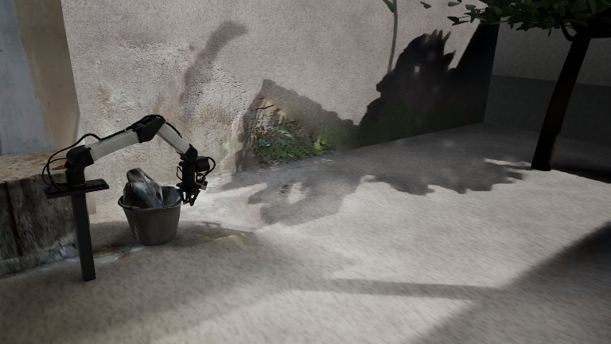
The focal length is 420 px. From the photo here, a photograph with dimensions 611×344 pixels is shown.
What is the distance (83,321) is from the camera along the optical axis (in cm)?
147.1

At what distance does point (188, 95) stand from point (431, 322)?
1943mm

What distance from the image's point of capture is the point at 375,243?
2.104 m

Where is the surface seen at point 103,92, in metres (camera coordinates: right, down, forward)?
(-1.115, -0.438, 2.337)

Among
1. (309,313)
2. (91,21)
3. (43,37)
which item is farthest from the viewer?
(91,21)

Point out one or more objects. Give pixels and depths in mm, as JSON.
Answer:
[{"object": "bucket", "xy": [143, 221], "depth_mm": 1927}]

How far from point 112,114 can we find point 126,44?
395mm

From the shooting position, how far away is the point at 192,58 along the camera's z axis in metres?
2.623

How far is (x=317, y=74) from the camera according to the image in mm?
3322

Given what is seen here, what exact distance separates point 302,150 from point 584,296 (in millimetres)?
2170

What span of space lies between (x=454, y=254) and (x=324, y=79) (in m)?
1.860

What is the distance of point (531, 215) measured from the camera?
2514 millimetres

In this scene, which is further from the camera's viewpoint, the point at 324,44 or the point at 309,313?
the point at 324,44

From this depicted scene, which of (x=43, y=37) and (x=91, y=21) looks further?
(x=91, y=21)

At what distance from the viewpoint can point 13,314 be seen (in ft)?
4.900

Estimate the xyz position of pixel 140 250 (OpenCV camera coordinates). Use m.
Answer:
(-0.763, 0.362, 1.952)

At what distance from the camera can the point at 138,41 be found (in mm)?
2386

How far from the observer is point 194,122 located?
107.83 inches
